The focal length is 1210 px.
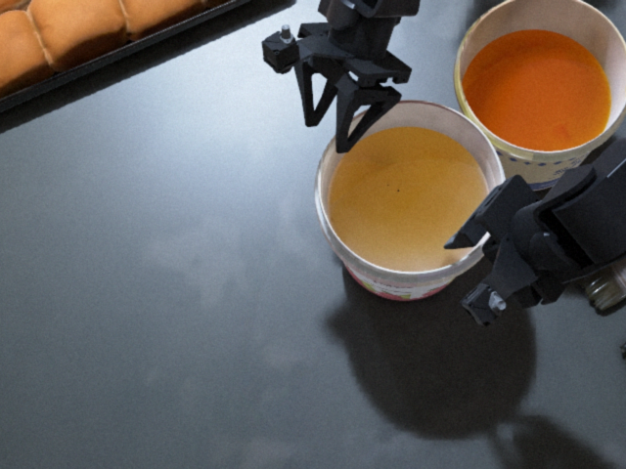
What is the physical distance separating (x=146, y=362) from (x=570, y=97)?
534 millimetres

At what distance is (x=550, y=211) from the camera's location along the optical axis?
1.001m

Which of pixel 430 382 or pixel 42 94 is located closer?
pixel 430 382

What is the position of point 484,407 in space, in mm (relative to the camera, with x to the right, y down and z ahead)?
(182, 184, 1279)

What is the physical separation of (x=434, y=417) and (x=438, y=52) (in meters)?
0.421

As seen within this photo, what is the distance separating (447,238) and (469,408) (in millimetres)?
201

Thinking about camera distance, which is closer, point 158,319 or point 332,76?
point 332,76

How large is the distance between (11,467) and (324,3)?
58.9cm

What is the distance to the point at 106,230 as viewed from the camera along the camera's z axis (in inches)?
53.10

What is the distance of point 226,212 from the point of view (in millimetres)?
1349

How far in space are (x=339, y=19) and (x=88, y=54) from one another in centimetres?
39.5

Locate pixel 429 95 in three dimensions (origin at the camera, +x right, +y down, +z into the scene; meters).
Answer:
(0.134, -0.159, 1.379)

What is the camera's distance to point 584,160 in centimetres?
135.1

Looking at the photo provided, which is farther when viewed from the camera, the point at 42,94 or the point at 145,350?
the point at 42,94

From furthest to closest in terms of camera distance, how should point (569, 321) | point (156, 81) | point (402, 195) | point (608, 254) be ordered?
point (156, 81) → point (569, 321) → point (402, 195) → point (608, 254)

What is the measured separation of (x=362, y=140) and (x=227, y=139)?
20.7 centimetres

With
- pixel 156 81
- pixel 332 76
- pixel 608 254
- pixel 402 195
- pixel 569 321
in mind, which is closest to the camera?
pixel 608 254

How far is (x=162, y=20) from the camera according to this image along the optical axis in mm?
1371

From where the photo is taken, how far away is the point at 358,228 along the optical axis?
3.952 ft

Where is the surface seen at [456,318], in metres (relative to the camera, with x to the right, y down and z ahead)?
(0.155, 0.091, 1.307)

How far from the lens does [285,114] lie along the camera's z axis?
54.29 inches

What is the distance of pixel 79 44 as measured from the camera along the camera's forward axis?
4.449ft

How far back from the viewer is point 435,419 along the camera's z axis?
4.192 feet
